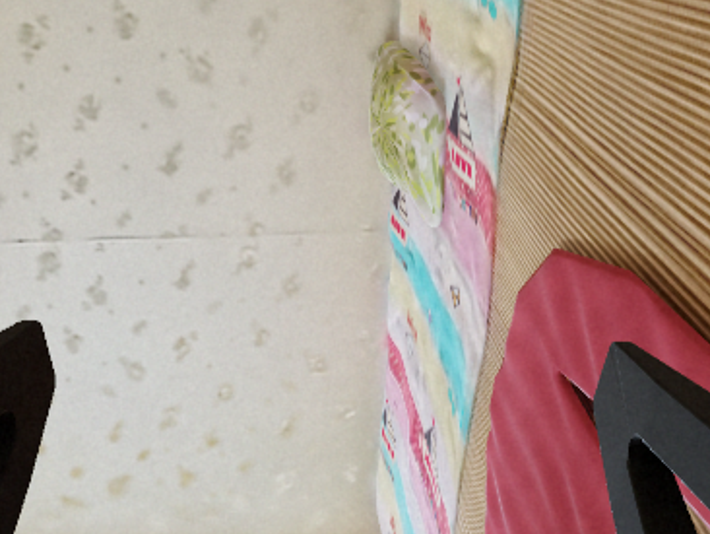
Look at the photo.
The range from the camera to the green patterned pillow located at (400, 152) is 1.31 m.
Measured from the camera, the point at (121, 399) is 1.86 m away.
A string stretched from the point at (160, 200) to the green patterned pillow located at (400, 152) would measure 0.61 m.
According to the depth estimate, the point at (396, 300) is 1.62 m from the camera.
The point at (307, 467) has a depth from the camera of 2.01 m.
